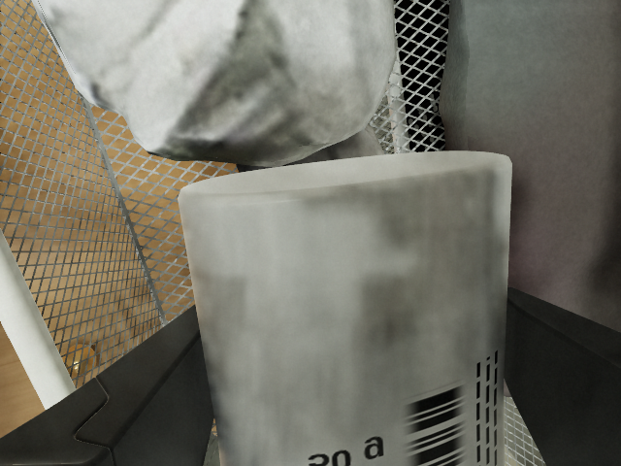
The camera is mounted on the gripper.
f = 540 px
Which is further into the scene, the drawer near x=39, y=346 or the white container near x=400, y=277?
drawer
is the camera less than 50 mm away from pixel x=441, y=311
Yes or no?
no
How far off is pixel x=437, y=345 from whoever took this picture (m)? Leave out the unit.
0.085
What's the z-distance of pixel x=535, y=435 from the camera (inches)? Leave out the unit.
3.7
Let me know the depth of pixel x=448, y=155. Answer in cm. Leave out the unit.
9.8
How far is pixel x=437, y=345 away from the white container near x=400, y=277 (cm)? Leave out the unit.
1.4
